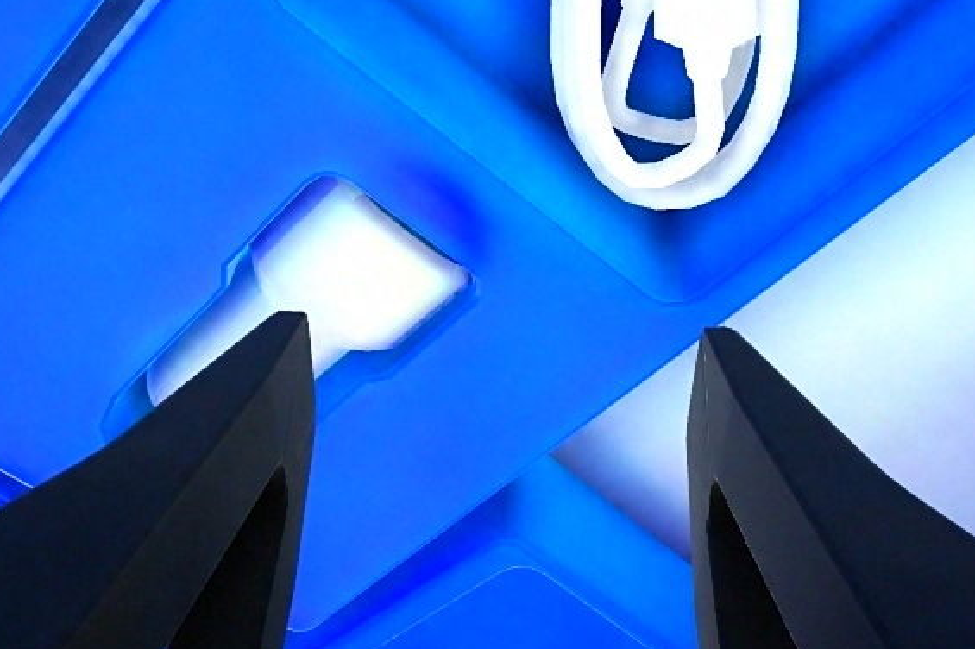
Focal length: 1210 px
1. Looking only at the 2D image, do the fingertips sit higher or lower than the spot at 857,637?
higher
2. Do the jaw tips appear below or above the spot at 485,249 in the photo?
below
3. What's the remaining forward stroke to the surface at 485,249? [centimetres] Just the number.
3.5
